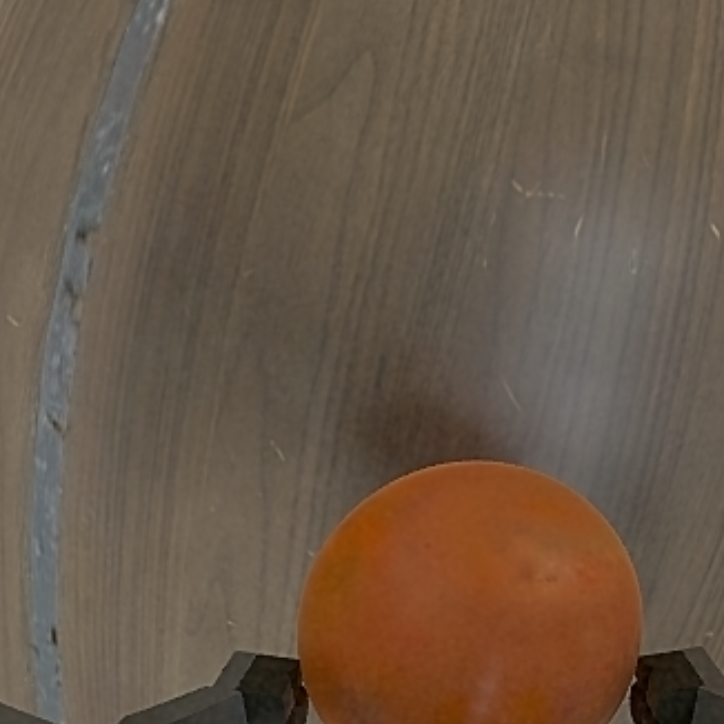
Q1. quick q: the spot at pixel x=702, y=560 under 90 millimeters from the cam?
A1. no

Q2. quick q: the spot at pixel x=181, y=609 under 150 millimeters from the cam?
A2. no

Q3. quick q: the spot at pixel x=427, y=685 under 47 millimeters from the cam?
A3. no

